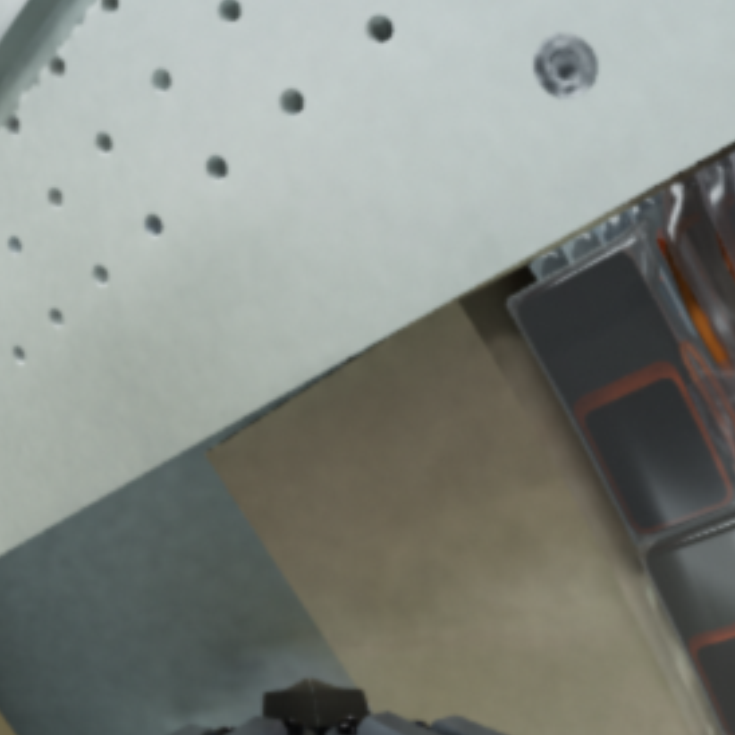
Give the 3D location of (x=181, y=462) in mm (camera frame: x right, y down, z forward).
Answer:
(-319, 163, 1358)

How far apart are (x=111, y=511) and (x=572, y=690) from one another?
1.260m

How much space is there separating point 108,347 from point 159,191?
0.161 feet

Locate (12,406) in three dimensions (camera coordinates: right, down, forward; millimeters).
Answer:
(-113, 12, 241)

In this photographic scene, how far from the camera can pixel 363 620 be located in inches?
16.58

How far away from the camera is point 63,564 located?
165.7 centimetres

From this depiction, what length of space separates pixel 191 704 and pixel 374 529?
140.2 cm

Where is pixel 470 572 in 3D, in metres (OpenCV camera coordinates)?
(0.054, 0.104, 0.404)

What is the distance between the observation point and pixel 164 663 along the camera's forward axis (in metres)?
1.595

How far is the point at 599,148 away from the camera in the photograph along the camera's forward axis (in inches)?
5.33

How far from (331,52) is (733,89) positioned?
7.6cm

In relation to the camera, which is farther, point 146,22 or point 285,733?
point 146,22

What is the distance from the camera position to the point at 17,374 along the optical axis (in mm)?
234

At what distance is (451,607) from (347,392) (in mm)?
127

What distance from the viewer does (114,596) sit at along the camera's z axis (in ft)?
5.250

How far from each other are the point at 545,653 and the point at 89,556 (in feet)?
4.557

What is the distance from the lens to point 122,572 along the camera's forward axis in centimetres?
155.5

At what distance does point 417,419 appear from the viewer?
1.278ft

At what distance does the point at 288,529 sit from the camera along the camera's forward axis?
414 millimetres
